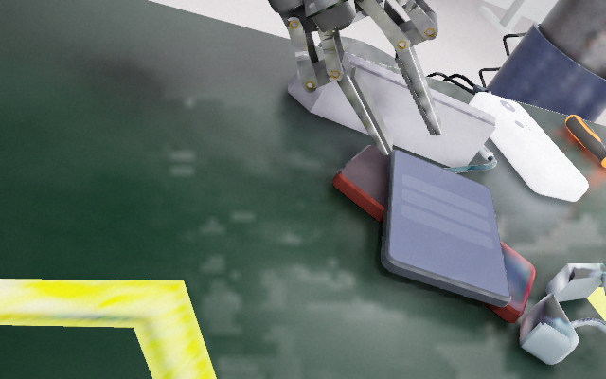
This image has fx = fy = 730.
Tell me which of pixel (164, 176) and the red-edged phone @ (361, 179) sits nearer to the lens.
pixel (164, 176)
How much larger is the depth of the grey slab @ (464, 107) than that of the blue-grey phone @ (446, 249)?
13 centimetres
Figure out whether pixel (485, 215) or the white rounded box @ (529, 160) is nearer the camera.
pixel (485, 215)
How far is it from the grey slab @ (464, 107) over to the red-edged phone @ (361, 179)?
15 centimetres
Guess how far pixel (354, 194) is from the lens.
54 centimetres
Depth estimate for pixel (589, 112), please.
115 centimetres
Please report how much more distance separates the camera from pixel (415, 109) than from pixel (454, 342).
16 centimetres
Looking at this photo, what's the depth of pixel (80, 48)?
52 centimetres
